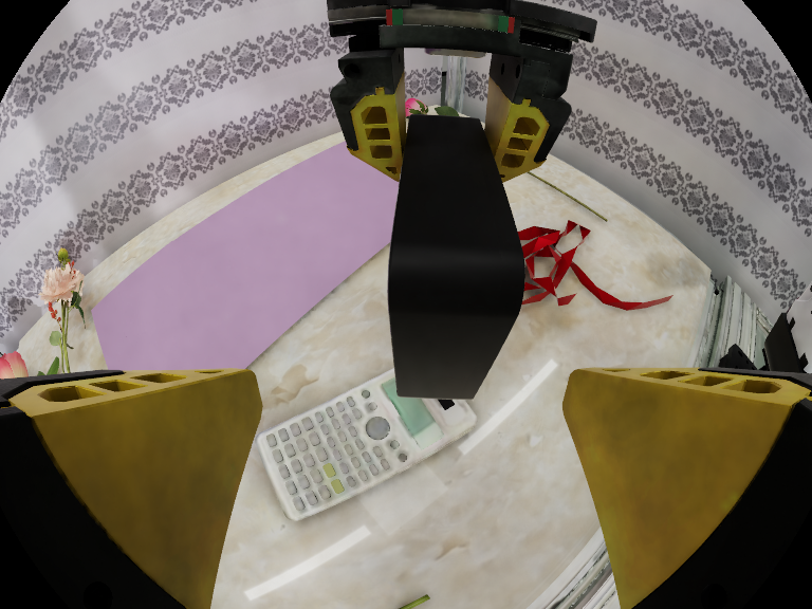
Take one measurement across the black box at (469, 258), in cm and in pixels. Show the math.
True size ≈ 4.0 cm
Endpoints: (389, 254), (524, 261)
Size in the image = √((524 - 389)² + (261 - 254)²) = 135 px
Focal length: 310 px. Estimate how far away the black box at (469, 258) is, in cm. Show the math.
Distance from the camera = focal length · true size / size in the image = 310 · 4.0 / 135 = 9.2 cm
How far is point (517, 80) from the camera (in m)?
0.09
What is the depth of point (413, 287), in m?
0.09
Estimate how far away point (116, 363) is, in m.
0.25
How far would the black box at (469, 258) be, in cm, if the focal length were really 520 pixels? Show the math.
Distance from the camera = focal length · true size / size in the image = 520 · 4.0 / 135 = 15.4 cm
